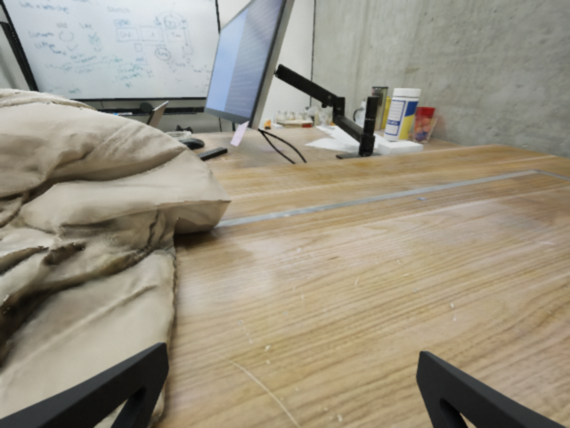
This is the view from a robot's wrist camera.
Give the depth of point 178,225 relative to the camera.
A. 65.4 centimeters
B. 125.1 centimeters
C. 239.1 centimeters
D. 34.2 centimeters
D.
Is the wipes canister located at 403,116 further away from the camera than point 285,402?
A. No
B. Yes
B.
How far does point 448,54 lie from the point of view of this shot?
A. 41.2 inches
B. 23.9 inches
A.
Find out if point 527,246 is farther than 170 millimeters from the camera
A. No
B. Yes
B.
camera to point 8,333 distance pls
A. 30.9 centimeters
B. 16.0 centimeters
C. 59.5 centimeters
B.
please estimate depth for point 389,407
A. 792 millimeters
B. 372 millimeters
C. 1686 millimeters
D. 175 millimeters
D.
